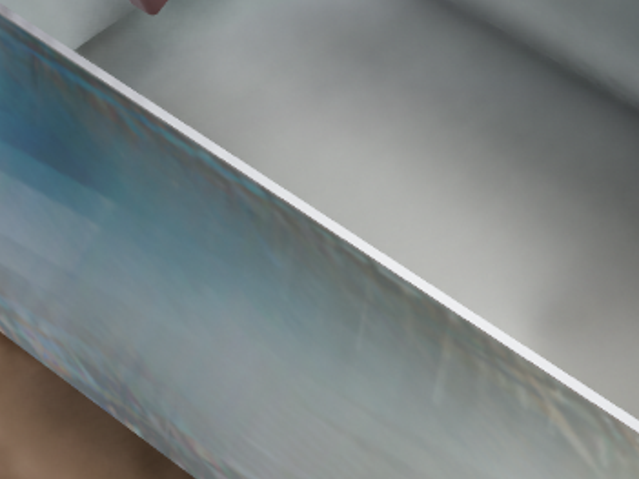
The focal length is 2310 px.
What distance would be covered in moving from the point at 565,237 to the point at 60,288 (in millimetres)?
69

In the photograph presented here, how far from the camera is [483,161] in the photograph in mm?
303

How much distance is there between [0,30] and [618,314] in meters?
0.088

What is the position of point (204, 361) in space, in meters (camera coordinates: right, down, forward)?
(-0.012, 0.013, 0.249)

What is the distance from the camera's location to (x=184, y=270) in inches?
9.55

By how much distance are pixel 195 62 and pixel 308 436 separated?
0.082m

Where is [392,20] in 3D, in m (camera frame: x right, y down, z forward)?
(0.010, -0.030, 0.320)

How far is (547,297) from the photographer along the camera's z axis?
11.30 inches

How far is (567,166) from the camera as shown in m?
0.304

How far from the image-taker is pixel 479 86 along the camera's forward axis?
313mm

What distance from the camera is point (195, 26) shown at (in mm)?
316

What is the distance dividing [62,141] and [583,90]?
0.094m

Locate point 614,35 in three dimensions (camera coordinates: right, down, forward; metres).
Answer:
(0.039, -0.027, 0.308)

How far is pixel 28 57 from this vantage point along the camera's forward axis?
0.789ft

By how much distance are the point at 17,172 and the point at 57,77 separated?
0.019 m

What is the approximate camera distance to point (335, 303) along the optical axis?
8.98 inches

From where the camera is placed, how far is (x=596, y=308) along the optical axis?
0.287 m

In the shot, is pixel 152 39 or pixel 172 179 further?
pixel 152 39

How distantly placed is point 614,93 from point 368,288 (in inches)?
3.93
